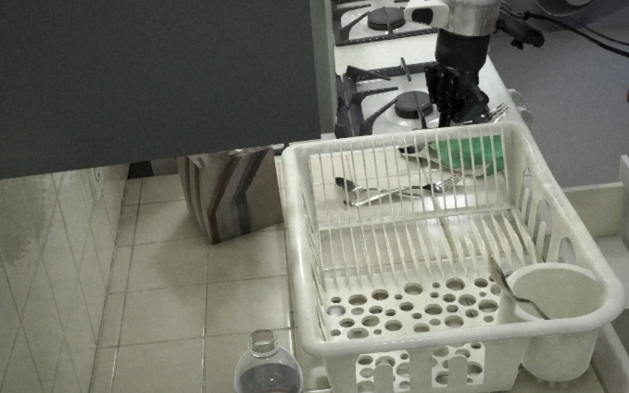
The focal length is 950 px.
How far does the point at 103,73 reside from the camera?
1.982 feet

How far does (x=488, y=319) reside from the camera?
1.164 m

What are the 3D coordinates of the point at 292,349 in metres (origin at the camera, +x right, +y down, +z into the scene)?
(-0.027, 0.185, 1.142)

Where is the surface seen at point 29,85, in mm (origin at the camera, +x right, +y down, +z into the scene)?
(-185, -72, 604)

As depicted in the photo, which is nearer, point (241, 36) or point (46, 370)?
point (241, 36)

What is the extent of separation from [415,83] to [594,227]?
427mm

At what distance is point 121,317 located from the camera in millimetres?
1220

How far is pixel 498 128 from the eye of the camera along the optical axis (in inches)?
52.67

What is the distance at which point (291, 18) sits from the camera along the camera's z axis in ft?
1.951

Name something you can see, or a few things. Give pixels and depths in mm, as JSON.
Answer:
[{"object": "white dish rack", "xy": [499, 354], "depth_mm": 1008}, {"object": "stove grate", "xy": [415, 69], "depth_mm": 1783}]

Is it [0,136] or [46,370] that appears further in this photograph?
[46,370]

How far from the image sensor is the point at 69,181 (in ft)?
3.660

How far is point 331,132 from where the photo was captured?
0.640 meters

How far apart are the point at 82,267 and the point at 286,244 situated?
1.016 feet

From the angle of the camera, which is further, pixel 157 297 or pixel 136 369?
pixel 157 297

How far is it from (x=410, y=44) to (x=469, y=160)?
1.621 feet

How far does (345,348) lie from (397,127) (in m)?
0.755

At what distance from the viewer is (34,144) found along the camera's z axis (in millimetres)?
627
